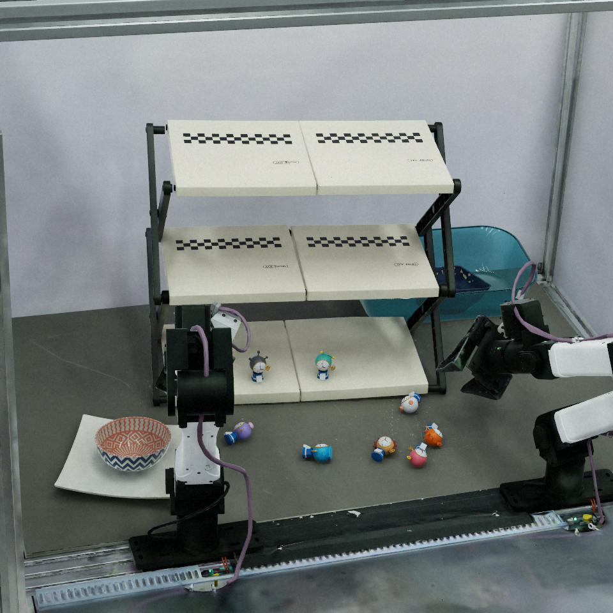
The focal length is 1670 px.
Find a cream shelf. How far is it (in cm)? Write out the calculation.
Position in the image: (416, 161)
Endpoints: (147, 263), (454, 263)
Apparent span = 454 - 147 = 307 px
True span ≈ 53.0 cm
Distance = focal length * true span / apparent span = 1670 * 53.0 / 307 = 288.3 cm
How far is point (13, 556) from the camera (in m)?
2.08
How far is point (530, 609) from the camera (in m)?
2.49
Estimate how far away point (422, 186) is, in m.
2.76
